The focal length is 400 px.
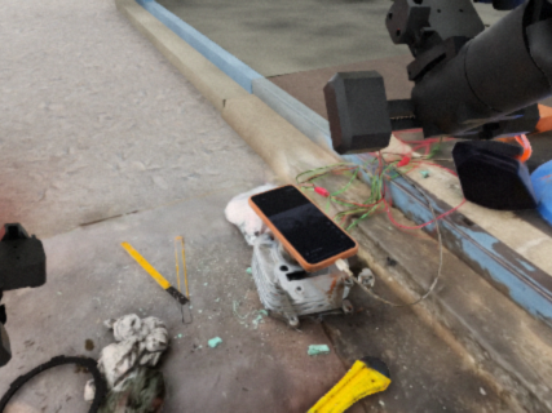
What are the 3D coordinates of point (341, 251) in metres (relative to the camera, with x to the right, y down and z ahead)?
(0.083, 0.056, 0.499)

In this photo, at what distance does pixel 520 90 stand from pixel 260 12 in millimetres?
1685

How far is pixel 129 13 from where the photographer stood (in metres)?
1.835

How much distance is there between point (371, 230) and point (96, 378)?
42.5 cm

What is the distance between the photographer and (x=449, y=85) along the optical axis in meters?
0.271

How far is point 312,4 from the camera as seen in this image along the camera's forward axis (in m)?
1.882

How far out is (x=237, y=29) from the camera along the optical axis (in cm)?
147.1

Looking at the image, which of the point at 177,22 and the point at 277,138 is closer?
the point at 277,138

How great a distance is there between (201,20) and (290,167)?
1058 millimetres

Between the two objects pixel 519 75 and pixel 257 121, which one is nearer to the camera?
pixel 519 75

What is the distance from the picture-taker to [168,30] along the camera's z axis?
159.9 cm

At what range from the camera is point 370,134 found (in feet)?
0.976

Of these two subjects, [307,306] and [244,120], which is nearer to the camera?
[307,306]

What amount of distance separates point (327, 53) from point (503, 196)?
0.832 m

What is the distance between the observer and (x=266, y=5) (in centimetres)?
183.1

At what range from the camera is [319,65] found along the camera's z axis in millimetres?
1152

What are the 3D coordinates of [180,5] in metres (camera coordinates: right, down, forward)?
(-0.423, -0.892, 1.783)
